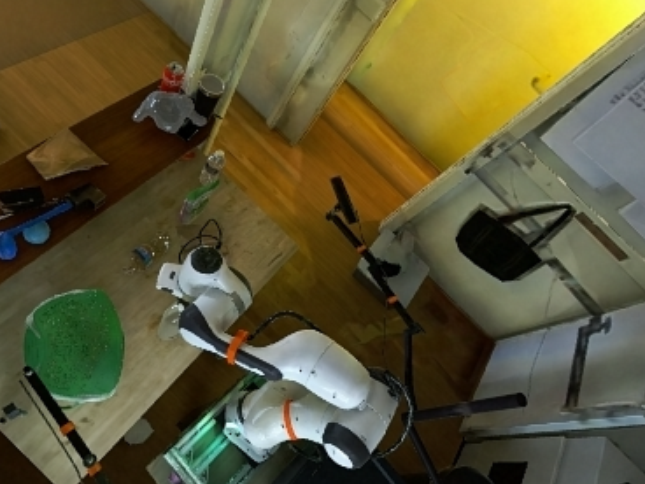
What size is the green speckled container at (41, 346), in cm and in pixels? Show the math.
Real size ≈ 25.2 cm
Opposite edges: (68, 293), (78, 394)
Size in pixels = √((78 − 68)² + (394 − 293)²) = 101 px
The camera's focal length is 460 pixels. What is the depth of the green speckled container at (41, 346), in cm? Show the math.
Distance from the camera = focal length × real size ÷ size in pixels = 460 × 25.2 ÷ 101 = 114.8 cm
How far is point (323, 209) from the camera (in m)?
3.068
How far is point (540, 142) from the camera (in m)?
2.184
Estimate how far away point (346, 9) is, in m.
2.361
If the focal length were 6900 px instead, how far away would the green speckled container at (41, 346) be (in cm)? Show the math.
Distance from the camera = focal length × real size ÷ size in pixels = 6900 × 25.2 ÷ 101 = 1721.6 cm
